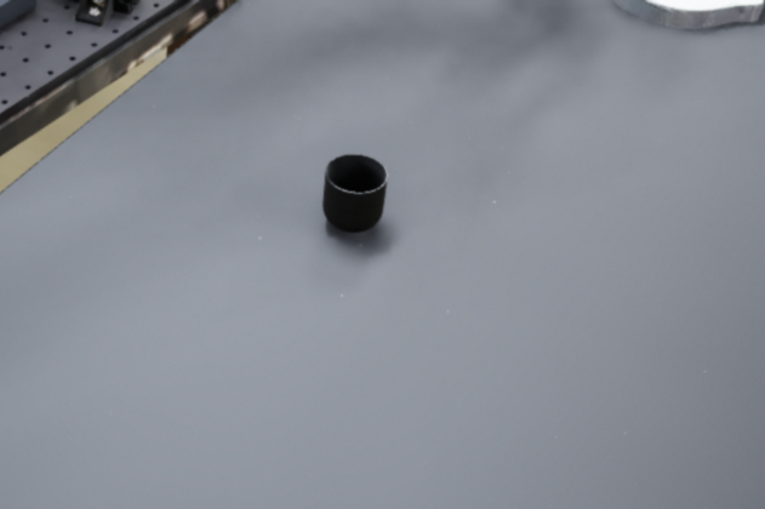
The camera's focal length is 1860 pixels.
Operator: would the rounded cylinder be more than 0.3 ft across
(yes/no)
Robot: no
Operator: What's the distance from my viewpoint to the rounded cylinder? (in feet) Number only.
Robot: 5.2
